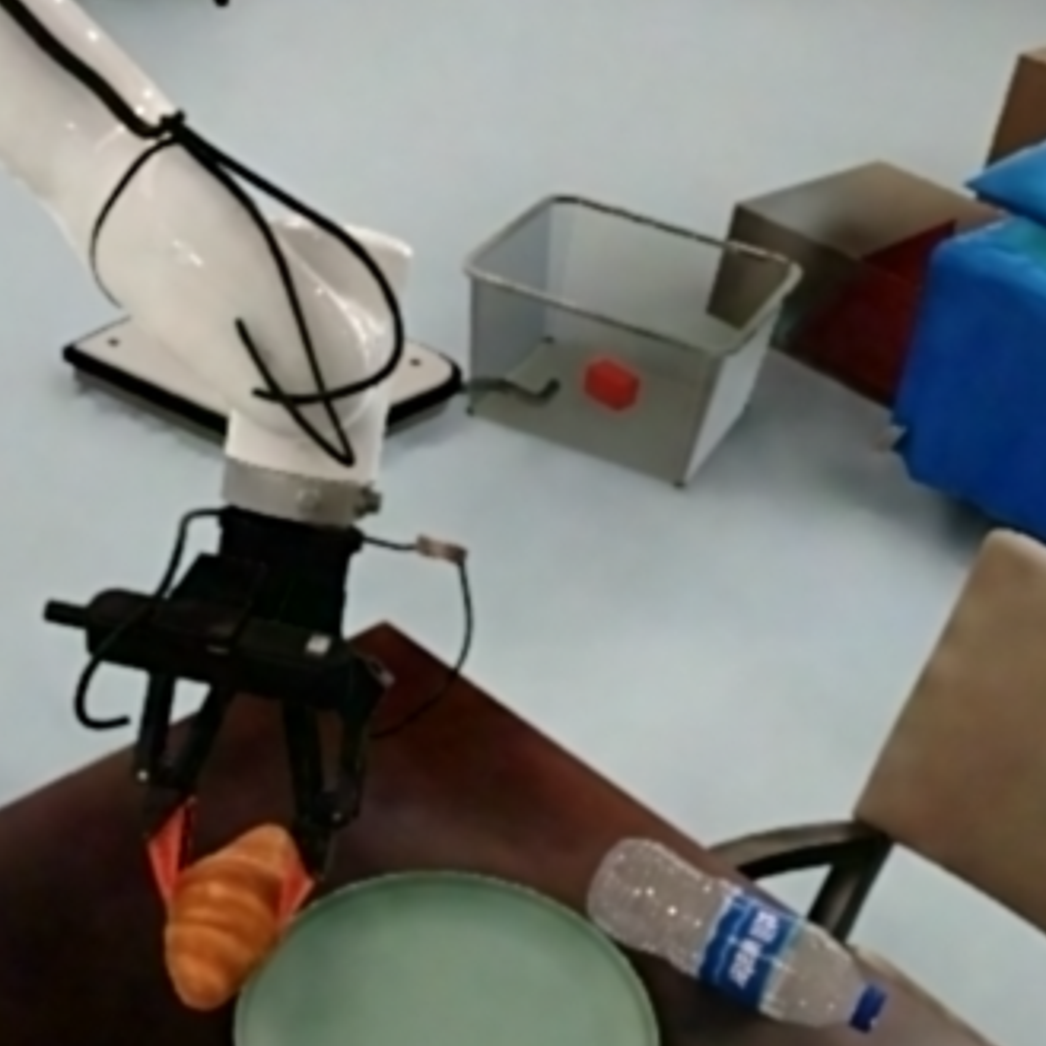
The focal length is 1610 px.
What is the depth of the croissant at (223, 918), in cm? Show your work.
True size ≈ 6.3 cm
Opposite edges: (168, 916), (276, 920)
Size in the image = sqrt((276 - 168)^2 + (920 - 916)^2) = 108 px
Depth = focal length * true size / size in the image = 1610 * 6.3 / 108 = 93.9 cm
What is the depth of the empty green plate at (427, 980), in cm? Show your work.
True size ≈ 26.1 cm
Opposite edges: (235, 1042), (658, 1042)
Size in the image = 658 - 235 = 423 px
Depth = focal length * true size / size in the image = 1610 * 26.1 / 423 = 99.3 cm
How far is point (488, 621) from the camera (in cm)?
265.1
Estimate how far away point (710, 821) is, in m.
2.35
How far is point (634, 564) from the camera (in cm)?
284.1
